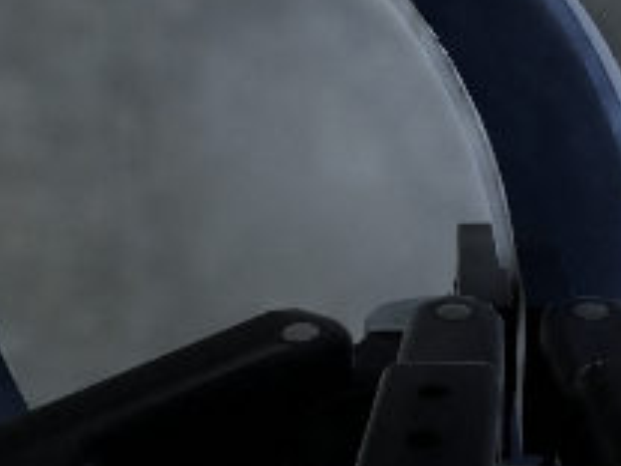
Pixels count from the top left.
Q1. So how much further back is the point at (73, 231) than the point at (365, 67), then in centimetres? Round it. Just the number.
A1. 5

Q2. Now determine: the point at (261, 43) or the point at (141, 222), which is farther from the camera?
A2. point at (141, 222)

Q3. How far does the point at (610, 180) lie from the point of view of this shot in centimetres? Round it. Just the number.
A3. 21

